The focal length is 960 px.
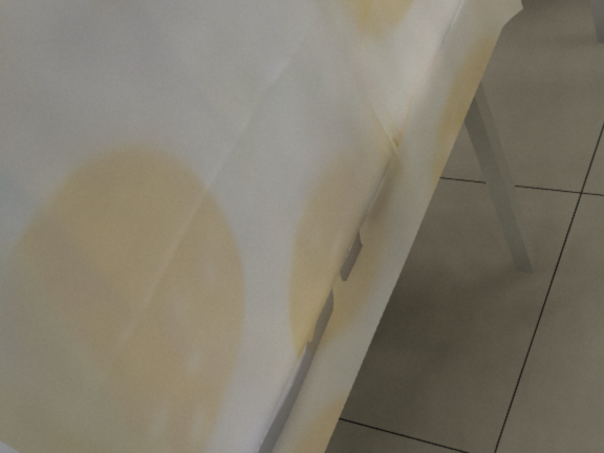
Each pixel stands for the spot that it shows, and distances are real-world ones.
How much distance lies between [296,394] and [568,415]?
0.81 meters

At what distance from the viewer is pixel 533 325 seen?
1830mm

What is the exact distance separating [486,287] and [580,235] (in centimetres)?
21.3

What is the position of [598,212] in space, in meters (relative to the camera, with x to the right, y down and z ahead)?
(0.594, -0.028, 1.928)

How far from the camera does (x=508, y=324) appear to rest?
1.85 metres

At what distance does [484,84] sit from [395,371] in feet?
2.50

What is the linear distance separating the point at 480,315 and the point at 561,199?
1.010ft

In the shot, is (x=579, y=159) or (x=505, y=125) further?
(x=505, y=125)

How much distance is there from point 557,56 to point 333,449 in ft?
3.45

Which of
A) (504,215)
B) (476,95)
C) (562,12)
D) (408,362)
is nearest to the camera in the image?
(476,95)

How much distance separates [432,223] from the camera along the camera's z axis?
206.3 cm

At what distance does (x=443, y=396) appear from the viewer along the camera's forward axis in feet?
5.94

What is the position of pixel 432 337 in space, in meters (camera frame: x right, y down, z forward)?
(0.258, 0.219, 1.895)

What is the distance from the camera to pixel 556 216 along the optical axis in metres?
1.96

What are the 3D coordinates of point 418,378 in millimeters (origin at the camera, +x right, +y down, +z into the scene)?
(226, 293, 1852)

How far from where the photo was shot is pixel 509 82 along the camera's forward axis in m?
2.23

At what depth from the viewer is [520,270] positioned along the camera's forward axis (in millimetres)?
1903

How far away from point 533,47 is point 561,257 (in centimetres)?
60.8

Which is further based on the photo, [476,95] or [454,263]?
[454,263]

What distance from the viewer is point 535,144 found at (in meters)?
2.09

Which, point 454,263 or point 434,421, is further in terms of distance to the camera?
point 454,263

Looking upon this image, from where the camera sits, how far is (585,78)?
214.9 cm

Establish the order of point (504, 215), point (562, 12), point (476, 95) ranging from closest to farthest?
point (476, 95) < point (504, 215) < point (562, 12)
